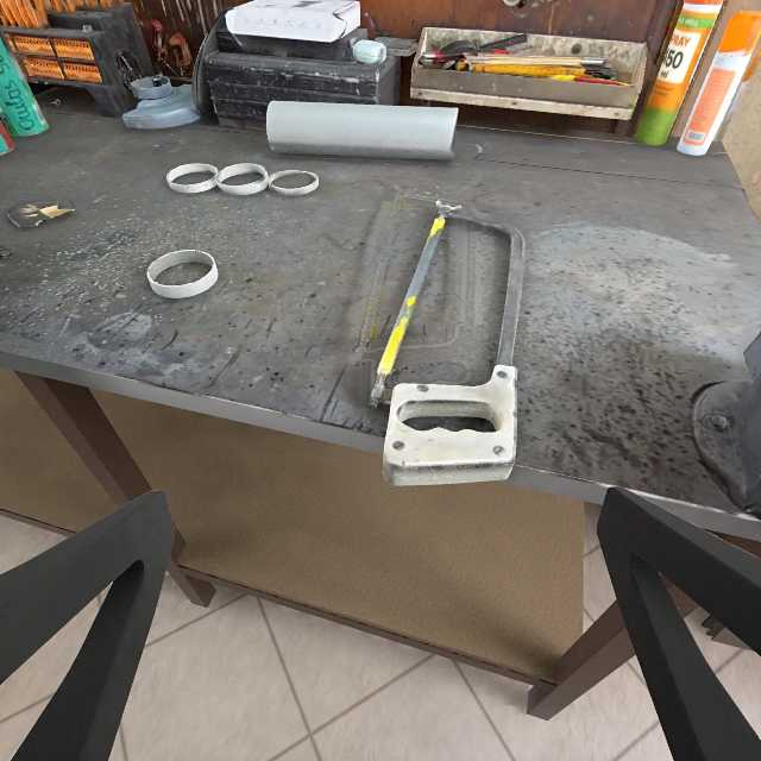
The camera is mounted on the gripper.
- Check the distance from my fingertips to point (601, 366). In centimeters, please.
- I'd put it at 42.0 cm.
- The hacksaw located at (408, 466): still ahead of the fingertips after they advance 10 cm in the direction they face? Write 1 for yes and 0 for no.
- 1
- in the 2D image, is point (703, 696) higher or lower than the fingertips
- Point (703, 696) is lower in the 2D image.
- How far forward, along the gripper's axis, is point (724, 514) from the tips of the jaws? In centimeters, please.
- Point (724, 514): 18.6 cm.
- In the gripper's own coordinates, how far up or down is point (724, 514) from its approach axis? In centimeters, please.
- The gripper's vertical error to point (724, 514), expressed in its own frame, is 18.6 cm down.
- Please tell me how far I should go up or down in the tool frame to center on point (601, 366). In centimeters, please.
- For the arm to point straight at point (601, 366), its up/down shift in the tool frame is 13.7 cm down.
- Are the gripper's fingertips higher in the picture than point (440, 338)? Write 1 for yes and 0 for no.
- 0.
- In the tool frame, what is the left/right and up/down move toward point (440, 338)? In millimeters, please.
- To line the gripper up with point (440, 338) in its own frame, it should move 64 mm to the right and 125 mm down.
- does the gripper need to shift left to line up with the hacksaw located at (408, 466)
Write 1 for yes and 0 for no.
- 0
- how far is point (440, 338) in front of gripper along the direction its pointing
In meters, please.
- 0.374 m or so.
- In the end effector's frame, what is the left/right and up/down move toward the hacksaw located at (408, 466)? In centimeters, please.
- You'd move 2.1 cm to the right and 15.0 cm down.
